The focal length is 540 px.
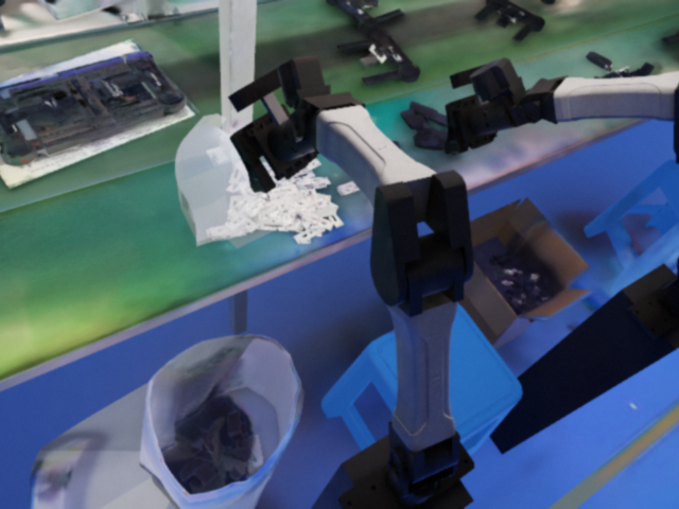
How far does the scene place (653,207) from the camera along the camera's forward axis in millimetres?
2085

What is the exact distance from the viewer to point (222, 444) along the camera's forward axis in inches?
45.78

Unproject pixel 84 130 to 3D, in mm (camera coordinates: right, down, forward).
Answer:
(-466, -226, 997)

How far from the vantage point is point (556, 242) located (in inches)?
63.06

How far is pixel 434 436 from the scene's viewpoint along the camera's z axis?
63.5 cm

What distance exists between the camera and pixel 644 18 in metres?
1.614

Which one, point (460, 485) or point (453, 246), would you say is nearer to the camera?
point (453, 246)

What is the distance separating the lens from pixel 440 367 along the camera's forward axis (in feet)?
1.950

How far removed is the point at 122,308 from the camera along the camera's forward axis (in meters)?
0.845

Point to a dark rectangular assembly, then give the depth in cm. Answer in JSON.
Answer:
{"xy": [80, 113], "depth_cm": 101.8}

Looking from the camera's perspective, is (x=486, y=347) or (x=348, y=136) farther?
(x=486, y=347)

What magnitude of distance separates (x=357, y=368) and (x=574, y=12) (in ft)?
3.992

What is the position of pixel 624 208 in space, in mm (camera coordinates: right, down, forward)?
(1068, -173, 1979)

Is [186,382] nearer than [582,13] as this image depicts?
Yes

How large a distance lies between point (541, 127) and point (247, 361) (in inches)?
33.83

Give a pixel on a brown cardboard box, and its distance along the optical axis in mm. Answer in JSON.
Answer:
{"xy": [518, 233], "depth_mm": 1696}

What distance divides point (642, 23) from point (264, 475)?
64.58 inches

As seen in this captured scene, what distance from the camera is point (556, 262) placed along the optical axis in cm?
161.2

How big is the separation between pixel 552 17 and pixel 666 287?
3.017 feet
